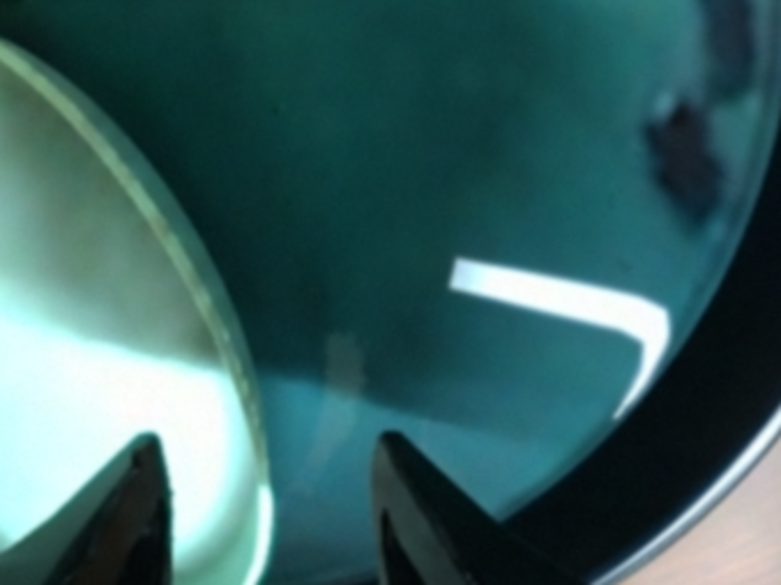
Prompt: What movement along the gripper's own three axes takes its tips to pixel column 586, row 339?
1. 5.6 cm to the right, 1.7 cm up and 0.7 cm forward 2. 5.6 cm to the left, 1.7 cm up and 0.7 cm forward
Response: 1

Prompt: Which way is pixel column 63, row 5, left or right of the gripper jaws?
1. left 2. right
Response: 1

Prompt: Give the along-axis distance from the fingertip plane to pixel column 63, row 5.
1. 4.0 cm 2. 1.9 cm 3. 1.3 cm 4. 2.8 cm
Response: 1

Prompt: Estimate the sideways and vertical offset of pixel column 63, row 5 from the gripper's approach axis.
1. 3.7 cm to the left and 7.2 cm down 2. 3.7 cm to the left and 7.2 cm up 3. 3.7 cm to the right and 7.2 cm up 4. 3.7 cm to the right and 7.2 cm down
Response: 2

